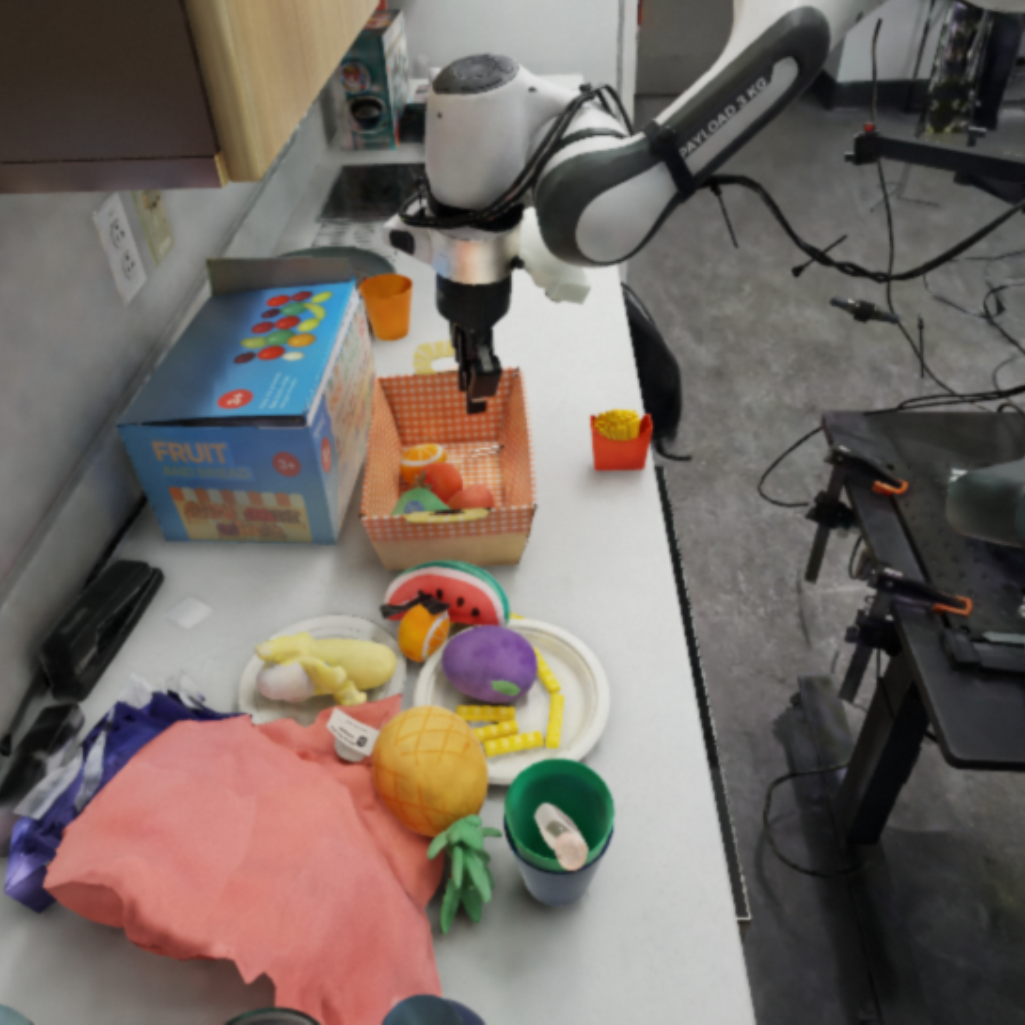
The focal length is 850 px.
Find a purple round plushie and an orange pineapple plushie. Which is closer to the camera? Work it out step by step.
Purple round plushie: at (506, 676), depth ≈ 75.0 cm
Orange pineapple plushie: at (424, 783), depth ≈ 64.1 cm
Comparison: 64.1 < 75.0
Closer to the camera: orange pineapple plushie
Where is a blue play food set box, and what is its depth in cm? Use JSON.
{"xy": [273, 414], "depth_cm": 85.0}
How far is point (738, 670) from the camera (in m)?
1.876
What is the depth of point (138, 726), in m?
0.723
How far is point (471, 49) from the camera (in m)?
2.415
